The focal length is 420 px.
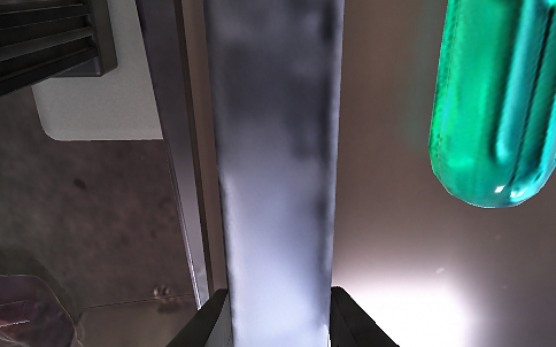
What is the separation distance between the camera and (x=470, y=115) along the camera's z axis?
8.0 cm

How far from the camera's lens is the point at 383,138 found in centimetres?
10.2

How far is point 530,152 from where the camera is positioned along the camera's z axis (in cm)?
7.8

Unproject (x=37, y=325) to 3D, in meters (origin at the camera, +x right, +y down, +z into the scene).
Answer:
(-0.678, 0.429, 1.186)

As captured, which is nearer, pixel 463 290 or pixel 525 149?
pixel 525 149

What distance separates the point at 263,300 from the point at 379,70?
65 millimetres

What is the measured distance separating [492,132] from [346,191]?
0.130 ft

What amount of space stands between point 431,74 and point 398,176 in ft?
0.086

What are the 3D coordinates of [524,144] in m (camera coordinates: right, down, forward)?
(0.046, -0.005, 0.078)

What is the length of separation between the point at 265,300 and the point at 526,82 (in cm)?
7.8

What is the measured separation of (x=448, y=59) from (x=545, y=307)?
88 mm

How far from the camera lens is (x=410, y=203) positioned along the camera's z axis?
110 millimetres

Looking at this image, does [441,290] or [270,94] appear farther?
[441,290]

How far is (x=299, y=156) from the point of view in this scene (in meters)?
0.093

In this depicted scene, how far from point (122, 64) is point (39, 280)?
2.512ft

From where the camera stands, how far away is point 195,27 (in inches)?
3.59

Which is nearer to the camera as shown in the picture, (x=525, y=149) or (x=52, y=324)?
(x=525, y=149)

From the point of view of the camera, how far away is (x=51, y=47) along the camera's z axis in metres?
0.598

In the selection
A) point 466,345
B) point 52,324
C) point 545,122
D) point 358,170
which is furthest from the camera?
point 52,324

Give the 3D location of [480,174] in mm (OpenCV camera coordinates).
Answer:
(39, 0, 81)

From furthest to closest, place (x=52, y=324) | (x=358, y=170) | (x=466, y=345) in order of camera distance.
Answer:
(x=52, y=324) > (x=466, y=345) > (x=358, y=170)

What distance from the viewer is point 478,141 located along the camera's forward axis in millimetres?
81

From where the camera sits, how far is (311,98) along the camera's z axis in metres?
0.088
